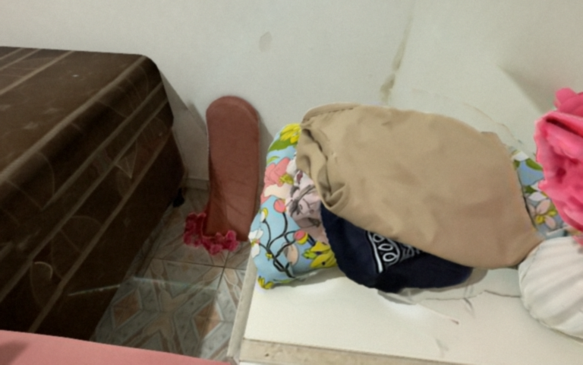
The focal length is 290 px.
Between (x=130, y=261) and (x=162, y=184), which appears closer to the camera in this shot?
(x=130, y=261)

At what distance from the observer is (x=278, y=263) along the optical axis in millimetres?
279

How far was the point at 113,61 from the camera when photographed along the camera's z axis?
109.5cm

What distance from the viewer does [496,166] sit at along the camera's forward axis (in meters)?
0.307

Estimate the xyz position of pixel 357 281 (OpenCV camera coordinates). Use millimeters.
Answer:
(56, 84, 248)

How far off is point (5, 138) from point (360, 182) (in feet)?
3.094

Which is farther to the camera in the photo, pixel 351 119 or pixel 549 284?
pixel 351 119

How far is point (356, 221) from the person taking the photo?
0.229 metres

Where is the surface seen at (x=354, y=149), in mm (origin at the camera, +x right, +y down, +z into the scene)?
(61, -32, 283)

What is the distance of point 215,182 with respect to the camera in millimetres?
1441

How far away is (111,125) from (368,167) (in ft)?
3.135

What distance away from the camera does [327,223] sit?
255mm

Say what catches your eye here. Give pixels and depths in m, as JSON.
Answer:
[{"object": "pink flower garland", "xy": [194, 231], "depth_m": 1.410}, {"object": "reddish-brown panel", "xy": [227, 176], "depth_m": 1.402}, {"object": "beige folded cloth", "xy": [379, 166], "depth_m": 0.270}]

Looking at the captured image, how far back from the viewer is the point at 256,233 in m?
0.307

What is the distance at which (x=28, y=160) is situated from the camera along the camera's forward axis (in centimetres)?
70.9

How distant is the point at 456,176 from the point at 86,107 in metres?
1.001

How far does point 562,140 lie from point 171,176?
139.6cm
